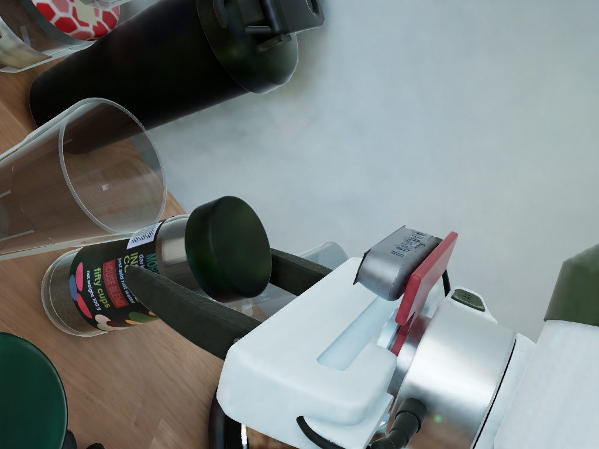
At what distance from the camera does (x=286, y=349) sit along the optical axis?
1.063 feet

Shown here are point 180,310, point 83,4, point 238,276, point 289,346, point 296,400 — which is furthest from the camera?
point 83,4

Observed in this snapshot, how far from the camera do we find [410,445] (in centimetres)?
35.2

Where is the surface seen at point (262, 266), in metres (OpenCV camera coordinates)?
(-0.025, 0.028, 0.418)

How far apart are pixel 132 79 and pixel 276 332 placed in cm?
21.5

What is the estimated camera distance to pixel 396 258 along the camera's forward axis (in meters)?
0.331

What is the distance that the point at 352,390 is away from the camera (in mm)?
306

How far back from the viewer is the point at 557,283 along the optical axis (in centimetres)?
26.1

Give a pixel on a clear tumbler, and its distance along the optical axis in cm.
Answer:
(48, 197), 32.6 cm

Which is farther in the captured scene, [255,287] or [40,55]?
[40,55]

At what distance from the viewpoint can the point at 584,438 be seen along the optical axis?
226 millimetres

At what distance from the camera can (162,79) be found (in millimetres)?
430

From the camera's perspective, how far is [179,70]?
0.422 m

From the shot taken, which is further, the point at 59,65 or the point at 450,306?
the point at 59,65

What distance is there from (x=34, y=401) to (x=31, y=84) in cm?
35.4

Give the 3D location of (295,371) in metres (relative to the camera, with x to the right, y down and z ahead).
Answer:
(-0.002, 0.072, 0.307)

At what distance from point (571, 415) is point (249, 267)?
8.75 inches

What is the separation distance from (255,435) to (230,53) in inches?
13.00
